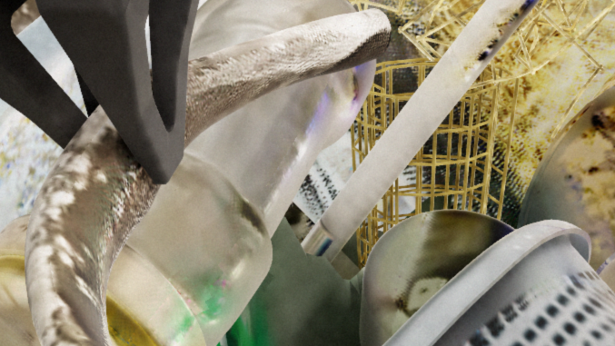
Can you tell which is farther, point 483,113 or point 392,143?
point 483,113

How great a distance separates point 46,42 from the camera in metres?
0.37

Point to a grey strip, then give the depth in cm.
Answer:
(429, 112), 39.4 cm

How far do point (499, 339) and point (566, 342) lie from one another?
24mm

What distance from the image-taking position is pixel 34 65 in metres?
0.23

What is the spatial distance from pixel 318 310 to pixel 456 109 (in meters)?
0.16

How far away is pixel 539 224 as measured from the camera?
0.30 metres

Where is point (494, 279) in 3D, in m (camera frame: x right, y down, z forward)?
(0.054, 0.031, 0.263)

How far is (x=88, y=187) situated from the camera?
0.23 metres

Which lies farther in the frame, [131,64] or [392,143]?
[392,143]

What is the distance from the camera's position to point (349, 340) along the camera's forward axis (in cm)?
43.6

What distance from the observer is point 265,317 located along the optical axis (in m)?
0.38

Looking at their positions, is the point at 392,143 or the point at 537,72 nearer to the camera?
the point at 392,143

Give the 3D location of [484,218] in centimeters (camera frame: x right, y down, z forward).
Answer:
(7.5, 1.9, 38.9)

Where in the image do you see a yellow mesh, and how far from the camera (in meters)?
[558, 26], 0.389 meters

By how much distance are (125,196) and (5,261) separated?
5.7 cm

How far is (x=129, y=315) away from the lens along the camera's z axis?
26.8cm

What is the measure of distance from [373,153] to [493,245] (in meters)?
0.14

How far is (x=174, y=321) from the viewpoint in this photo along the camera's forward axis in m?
0.28
